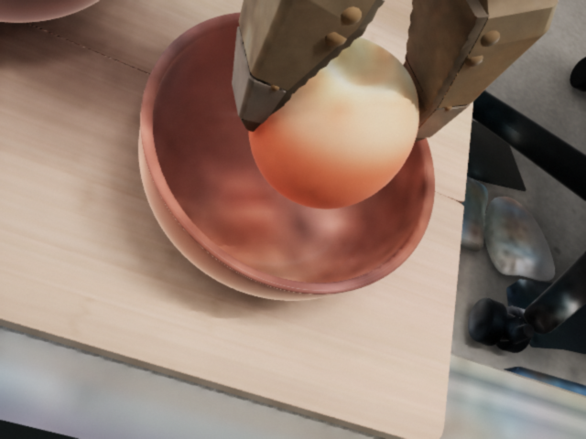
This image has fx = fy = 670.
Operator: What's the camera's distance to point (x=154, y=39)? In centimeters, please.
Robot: 37.2 cm
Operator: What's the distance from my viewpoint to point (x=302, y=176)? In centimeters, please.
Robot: 26.5 cm
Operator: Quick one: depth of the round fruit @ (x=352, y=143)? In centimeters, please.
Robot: 25.3 cm
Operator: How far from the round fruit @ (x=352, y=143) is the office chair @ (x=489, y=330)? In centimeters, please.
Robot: 69.8 cm
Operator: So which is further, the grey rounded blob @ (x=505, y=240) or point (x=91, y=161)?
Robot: the grey rounded blob @ (x=505, y=240)
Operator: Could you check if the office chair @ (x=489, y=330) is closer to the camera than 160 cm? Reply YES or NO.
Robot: YES
